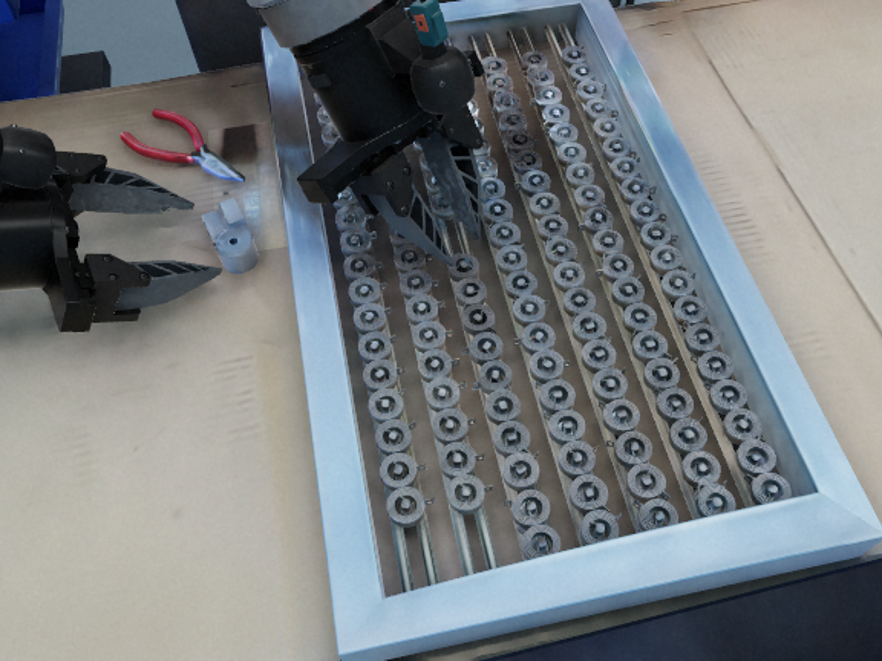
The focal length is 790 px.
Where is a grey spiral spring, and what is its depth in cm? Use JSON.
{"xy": [689, 468], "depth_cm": 45.4}
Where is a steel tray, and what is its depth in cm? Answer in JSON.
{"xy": [803, 446], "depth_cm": 45.0}
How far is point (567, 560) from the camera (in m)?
0.414
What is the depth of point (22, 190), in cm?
45.3
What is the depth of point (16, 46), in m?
1.105
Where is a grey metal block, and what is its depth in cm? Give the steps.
Pixel: (238, 257)
Edges: (219, 209), (246, 272)
Size in pixels = √((246 - 219)² + (272 - 209)²) = 69 px
Real size ≈ 5.0 cm
Distance = focal length × real size / size in pixels = 790 × 5.0 / 69 = 57.2 cm
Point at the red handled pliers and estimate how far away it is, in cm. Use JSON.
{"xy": [215, 164], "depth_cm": 60.8}
